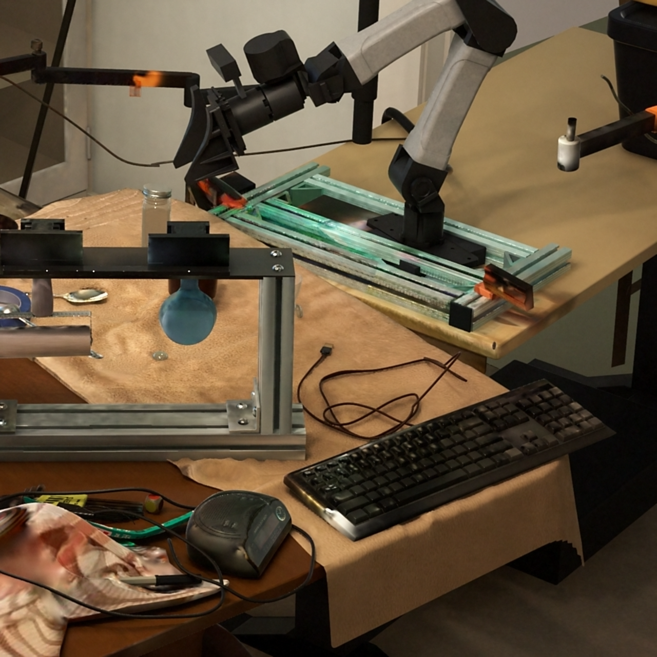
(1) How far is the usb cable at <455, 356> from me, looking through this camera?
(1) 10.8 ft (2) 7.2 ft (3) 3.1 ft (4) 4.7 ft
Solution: 1
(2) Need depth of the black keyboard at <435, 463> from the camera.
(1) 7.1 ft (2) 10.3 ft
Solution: 2
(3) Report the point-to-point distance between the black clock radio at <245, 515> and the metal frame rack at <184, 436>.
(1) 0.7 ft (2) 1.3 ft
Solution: 1
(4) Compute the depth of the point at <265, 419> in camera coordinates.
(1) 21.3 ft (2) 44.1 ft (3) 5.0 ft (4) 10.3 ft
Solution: 4
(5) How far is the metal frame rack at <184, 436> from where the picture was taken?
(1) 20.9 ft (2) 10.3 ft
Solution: 2
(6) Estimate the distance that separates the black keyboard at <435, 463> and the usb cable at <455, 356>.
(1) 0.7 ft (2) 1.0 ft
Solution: 1
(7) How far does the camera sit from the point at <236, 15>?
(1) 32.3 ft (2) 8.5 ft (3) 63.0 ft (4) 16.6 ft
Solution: 4
